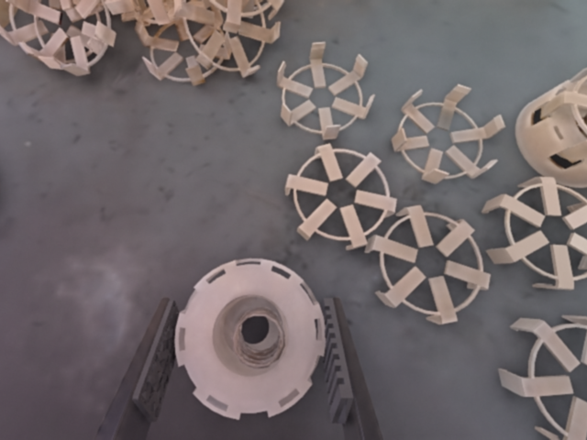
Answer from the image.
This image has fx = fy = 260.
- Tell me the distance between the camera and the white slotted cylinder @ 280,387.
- It's 10.7 cm away.
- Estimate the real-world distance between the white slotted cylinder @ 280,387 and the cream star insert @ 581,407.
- My estimate is 14.7 cm.
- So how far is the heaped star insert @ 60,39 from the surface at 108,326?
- Just about 18.7 cm.
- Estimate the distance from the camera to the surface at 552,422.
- It's 13.4 cm away.
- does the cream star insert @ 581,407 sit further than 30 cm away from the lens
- nope
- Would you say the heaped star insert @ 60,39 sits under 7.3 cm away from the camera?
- nope
